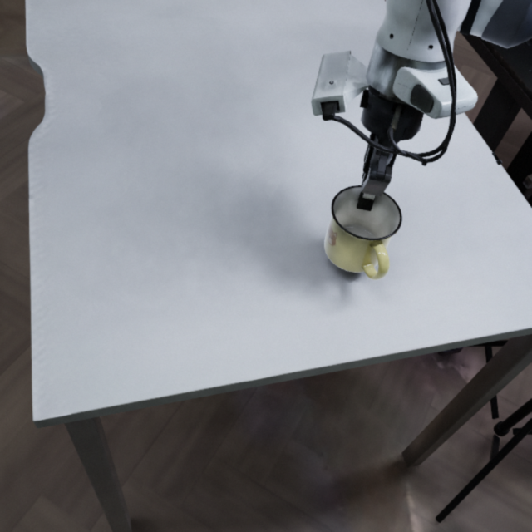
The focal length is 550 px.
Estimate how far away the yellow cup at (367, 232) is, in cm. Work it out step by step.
Physical size ≈ 8.5 cm
Edge pixels: (329, 222), (390, 239)
Apparent size = √((390 − 329)² + (239 − 222)²) = 63 px
Depth = focal length × physical size / apparent size = 550 × 8.5 / 63 = 74.2 cm
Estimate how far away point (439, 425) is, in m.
1.213
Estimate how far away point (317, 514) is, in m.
1.304
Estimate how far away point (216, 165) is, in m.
0.910
